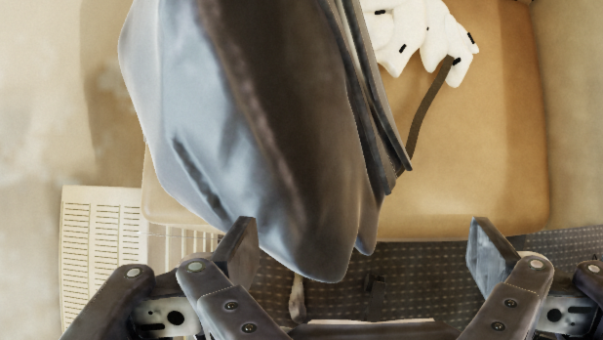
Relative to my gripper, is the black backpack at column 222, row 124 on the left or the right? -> left
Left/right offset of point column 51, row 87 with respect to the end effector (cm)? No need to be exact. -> 33 cm to the left
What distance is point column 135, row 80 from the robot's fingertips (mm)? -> ~212 mm
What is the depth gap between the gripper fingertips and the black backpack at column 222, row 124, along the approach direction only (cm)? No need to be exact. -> ~6 cm
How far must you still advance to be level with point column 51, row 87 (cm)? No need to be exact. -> ~17 cm
